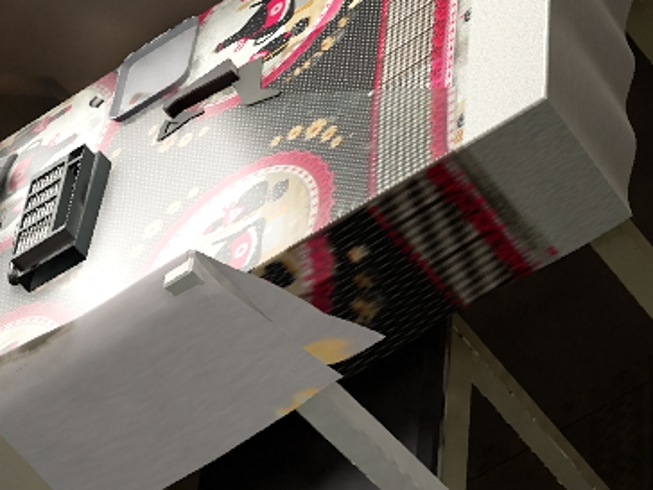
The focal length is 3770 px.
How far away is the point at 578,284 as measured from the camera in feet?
15.875

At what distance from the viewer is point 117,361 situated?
3849 millimetres

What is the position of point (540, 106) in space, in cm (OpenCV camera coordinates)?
(21.9, -14.1, 385.8)

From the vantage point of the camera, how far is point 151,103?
4516 millimetres

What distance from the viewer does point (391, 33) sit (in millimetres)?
4216

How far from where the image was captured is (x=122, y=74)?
462.9 centimetres

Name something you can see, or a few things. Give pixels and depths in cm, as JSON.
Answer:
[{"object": "light grey flat tray", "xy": [151, 85], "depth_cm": 455.7}, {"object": "white towel", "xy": [176, 372], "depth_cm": 386.0}, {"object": "dark grey bit tray", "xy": [60, 200], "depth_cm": 435.8}, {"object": "dark grey bit case", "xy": [33, 277], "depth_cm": 435.8}]

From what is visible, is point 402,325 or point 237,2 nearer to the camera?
point 402,325

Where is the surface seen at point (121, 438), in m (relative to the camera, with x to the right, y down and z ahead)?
(-0.213, 0.201, 3.914)

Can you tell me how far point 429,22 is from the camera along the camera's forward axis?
4.172 meters

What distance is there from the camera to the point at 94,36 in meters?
4.682

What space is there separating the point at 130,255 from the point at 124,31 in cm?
52.4

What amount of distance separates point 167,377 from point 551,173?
45.0 centimetres

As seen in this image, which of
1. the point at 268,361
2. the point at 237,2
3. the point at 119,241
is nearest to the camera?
the point at 268,361

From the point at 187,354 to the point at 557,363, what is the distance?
1.152 metres

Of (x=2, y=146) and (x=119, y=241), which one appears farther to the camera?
(x=2, y=146)

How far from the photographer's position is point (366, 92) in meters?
4.142

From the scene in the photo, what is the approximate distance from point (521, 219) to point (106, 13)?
2.959 feet
